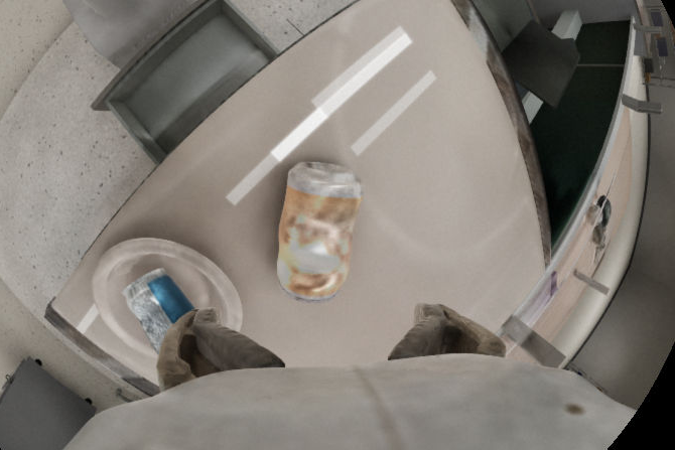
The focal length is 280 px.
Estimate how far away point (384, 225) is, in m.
0.281
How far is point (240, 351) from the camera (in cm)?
6.7
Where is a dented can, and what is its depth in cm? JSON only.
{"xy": [325, 244], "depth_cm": 20.5}
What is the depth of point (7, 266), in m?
0.880
